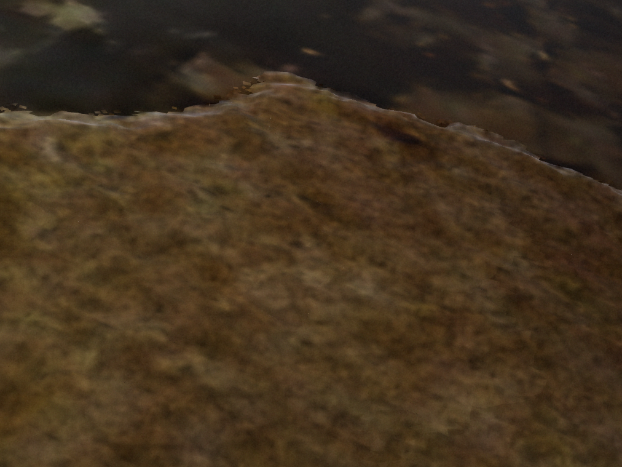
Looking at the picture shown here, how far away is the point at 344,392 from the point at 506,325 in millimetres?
44

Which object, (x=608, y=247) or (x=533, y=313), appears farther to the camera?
(x=608, y=247)

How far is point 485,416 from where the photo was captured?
0.700 ft

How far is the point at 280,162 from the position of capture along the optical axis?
0.267m

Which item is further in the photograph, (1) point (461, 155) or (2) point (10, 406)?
(1) point (461, 155)

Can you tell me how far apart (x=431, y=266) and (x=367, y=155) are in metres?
0.041

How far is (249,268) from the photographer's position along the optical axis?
9.19 inches

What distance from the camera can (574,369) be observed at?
231mm

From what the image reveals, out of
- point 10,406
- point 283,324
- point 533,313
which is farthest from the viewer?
point 533,313

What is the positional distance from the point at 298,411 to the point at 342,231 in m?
0.057

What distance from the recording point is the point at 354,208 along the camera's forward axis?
25.9cm

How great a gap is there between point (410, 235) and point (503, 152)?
0.174ft

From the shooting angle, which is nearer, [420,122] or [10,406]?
[10,406]

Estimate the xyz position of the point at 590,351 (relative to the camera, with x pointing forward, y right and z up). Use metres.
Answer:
(0.237, 0.054, -0.023)

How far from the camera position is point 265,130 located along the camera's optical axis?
0.278 m

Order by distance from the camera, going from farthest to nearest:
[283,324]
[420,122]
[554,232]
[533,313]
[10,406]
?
[420,122], [554,232], [533,313], [283,324], [10,406]

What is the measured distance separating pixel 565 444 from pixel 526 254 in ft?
0.195

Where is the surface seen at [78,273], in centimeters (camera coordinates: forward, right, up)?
(21.8, -4.1, -0.7)

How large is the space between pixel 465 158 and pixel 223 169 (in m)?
0.063

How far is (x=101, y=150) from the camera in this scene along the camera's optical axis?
0.833ft

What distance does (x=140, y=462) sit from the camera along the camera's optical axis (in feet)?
0.604

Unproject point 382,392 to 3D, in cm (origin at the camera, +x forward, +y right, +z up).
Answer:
(21.2, 1.2, -2.7)

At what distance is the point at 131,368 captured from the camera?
7.90 inches
